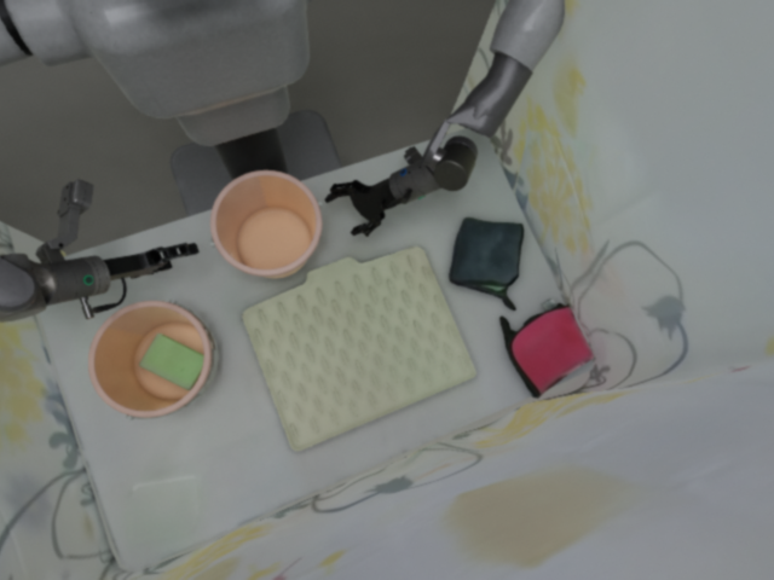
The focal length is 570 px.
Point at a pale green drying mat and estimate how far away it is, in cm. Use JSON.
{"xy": [363, 341], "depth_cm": 114.9}
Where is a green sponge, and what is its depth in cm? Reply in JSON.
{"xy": [177, 360], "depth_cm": 107.1}
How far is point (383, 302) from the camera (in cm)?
116.8
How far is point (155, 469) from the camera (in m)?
1.063
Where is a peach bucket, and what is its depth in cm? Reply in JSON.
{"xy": [249, 238], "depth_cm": 115.4}
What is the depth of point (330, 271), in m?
1.163
